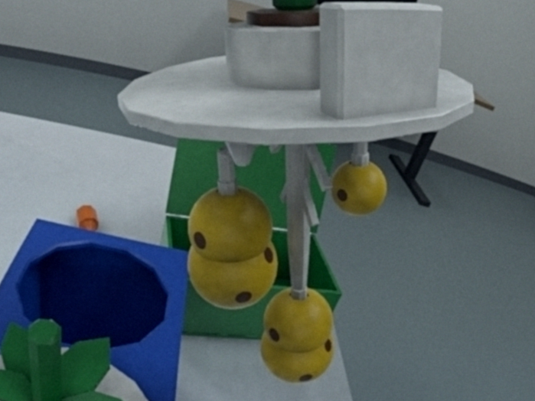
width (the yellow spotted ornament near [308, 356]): 2.7 cm
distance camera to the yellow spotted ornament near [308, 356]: 17.9 cm
